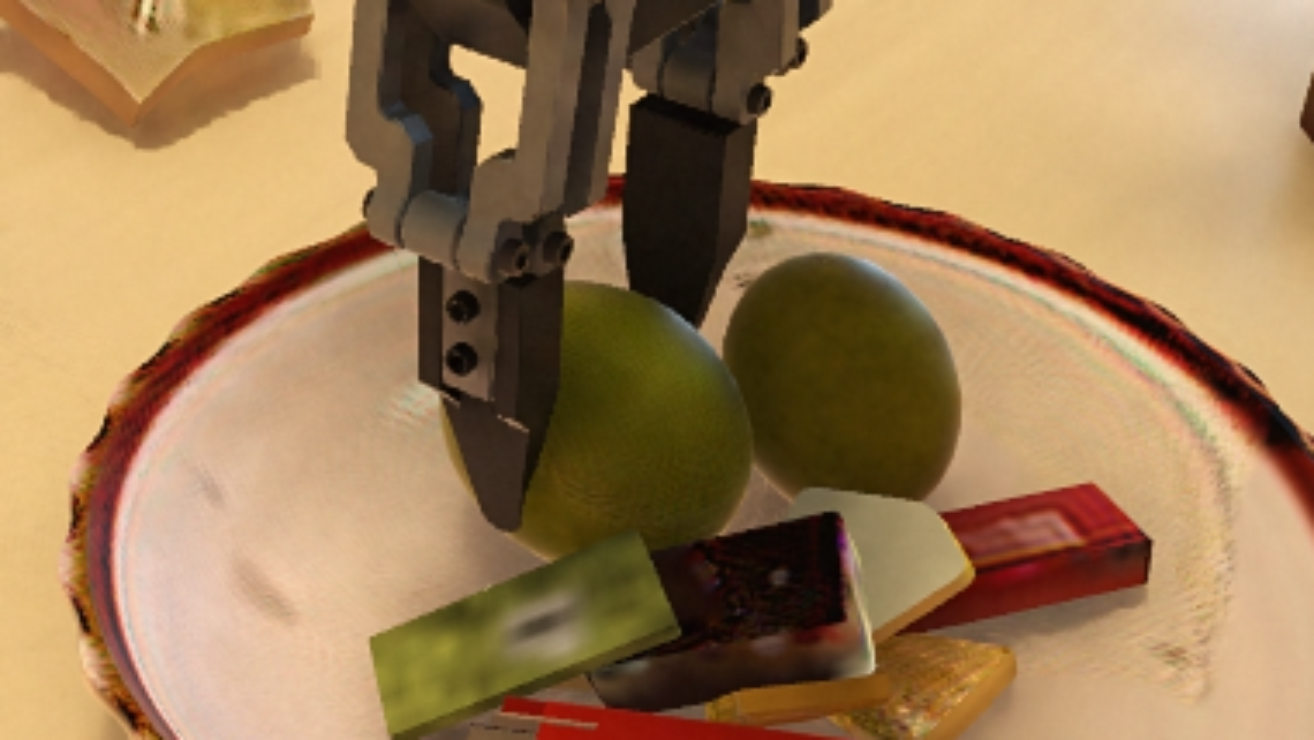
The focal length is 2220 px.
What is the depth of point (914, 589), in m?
0.380
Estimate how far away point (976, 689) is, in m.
0.387
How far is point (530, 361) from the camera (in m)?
0.359
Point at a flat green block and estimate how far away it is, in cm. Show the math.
Location: (575, 606)
Opposite edges: (378, 691), (660, 581)
Size in the image = sqrt((660 - 378)^2 + (691 - 581)^2) = 303 px
Actual size: about 5.2 cm
Depth = focal length * actual size / size in the image = 2220 * 5.2 / 303 = 38.1 cm
